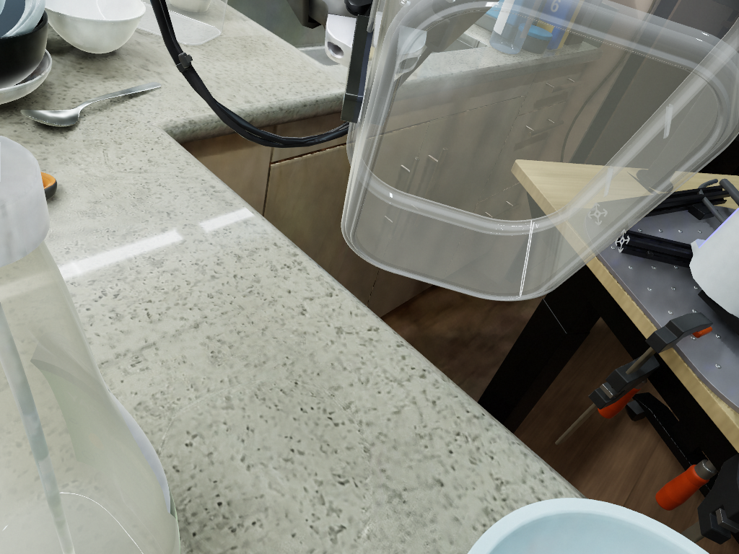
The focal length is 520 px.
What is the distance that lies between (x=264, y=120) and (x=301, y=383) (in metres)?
0.436

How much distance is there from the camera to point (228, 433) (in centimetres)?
33.3

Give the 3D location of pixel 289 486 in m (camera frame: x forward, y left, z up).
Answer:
(0.318, 0.049, -0.127)

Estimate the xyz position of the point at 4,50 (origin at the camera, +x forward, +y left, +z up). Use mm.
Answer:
(492, 344, 213)

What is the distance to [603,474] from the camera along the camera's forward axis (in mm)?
1447

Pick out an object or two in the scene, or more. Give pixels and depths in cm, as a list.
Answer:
- metal spoon (53, 116): 54.6 cm

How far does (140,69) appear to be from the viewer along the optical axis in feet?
2.226

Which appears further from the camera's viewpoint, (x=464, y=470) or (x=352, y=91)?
(x=464, y=470)

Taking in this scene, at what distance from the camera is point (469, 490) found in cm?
34.5

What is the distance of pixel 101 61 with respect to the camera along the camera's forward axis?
0.668 metres

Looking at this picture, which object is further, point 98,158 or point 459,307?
point 459,307

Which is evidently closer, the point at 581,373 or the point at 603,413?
the point at 603,413

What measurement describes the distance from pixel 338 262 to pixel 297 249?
25.63 inches

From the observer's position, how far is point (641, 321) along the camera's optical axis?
2.052ft

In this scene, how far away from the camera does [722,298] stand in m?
0.606

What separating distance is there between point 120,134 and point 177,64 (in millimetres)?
271

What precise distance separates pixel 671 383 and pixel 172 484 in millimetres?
559

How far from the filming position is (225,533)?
289 mm
